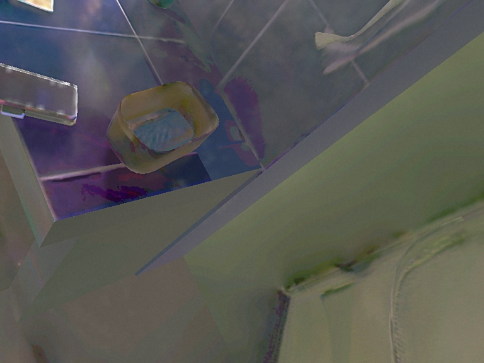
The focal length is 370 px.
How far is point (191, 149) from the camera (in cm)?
67.6
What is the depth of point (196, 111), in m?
0.716
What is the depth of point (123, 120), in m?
0.555
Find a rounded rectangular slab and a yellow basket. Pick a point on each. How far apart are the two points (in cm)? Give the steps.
Rounded rectangular slab: pixel (17, 97), depth ≈ 53.8 cm
Yellow basket: pixel (125, 152), depth ≈ 58.2 cm
Difference across the image ≈ 16.4 cm
Depth difference = 58.2 - 53.8 = 4.4 cm
Distance = √(difference across the image² + depth difference²) = √(16.4² + 4.4²) = 17.0 cm
